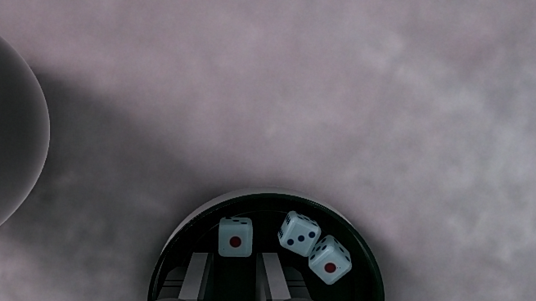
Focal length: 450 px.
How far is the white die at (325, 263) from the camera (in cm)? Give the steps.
True span ≈ 1.4 cm
Opposite edges: (316, 273), (343, 246)
Apparent span = sqrt((343 - 316)^2 + (273 - 246)^2) = 38 px
Distance = focal length * true span / apparent span = 450 * 1.4 / 38 = 16.6 cm
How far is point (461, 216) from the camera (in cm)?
16.9
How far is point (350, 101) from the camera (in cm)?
16.0
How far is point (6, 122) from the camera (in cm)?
10.6
